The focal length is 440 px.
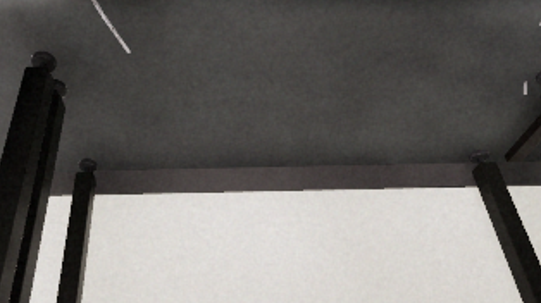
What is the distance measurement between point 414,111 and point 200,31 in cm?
58.4

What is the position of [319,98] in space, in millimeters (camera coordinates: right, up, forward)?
(107, 122, 1099)

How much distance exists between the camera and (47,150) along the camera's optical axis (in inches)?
32.75

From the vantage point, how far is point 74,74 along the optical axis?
0.95 metres

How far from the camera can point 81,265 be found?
101.6cm

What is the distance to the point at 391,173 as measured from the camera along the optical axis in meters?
1.34

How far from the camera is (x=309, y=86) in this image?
1061 millimetres

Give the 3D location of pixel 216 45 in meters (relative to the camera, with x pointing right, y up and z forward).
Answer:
(-0.122, 0.218, 0.931)

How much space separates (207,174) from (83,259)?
0.42m

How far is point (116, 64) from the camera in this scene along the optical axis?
3.076 feet

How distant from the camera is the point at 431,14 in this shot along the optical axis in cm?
93.7

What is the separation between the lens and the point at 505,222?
1200 mm

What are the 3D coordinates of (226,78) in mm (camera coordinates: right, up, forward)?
(-109, 163, 1009)

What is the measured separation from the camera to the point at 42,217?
0.78m
